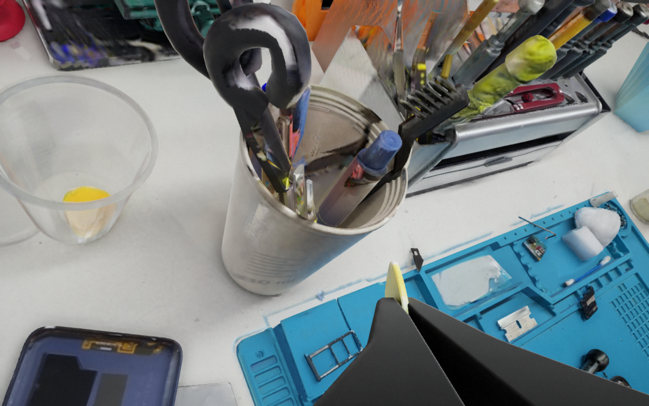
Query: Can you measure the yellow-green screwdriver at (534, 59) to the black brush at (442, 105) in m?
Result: Approx. 0.066 meters.
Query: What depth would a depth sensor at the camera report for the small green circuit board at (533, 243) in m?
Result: Approx. 0.400 meters.
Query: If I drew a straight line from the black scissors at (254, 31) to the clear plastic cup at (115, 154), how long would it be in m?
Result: Approx. 0.153 meters.
